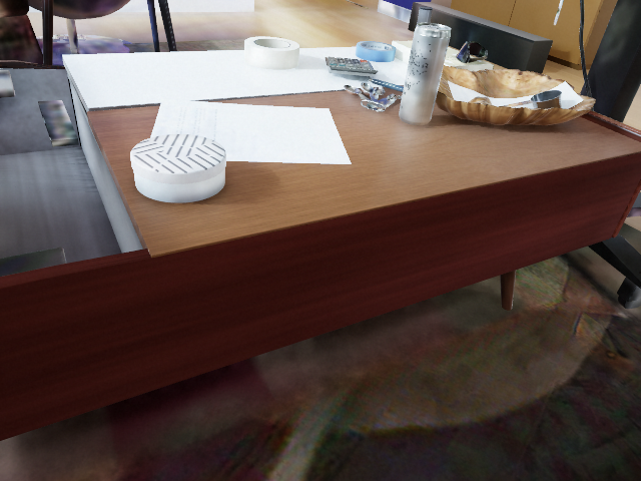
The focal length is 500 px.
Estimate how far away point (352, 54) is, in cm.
120.1
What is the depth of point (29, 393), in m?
0.502
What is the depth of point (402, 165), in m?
0.711
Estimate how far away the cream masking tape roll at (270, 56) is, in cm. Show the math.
Physical size ≈ 11.4 cm
Opposite edges: (244, 53), (299, 53)
Size in the image = 299 - 244 = 55 px
Depth = focal length × physical size / size in the image = 500 × 11.4 / 55 = 103.6 cm
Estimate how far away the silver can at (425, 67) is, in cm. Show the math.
Physical size ≈ 15.8 cm
Opposite edges: (414, 125), (434, 23)
Size in the image = √((434 - 414)² + (125 - 23)²) = 104 px
Depth = focal length × physical size / size in the image = 500 × 15.8 / 104 = 76.0 cm
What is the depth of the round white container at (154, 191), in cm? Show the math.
Physical size ≈ 10.0 cm
Opposite edges: (136, 188), (224, 185)
Size in the image = √((224 - 136)² + (188 - 185)²) = 88 px
Depth = focal length × physical size / size in the image = 500 × 10.0 / 88 = 56.8 cm
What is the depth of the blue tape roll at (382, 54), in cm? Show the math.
Physical size ≈ 9.3 cm
Opposite edges: (355, 51), (395, 51)
Size in the image = 395 - 355 = 40 px
Depth = focal length × physical size / size in the image = 500 × 9.3 / 40 = 116.2 cm
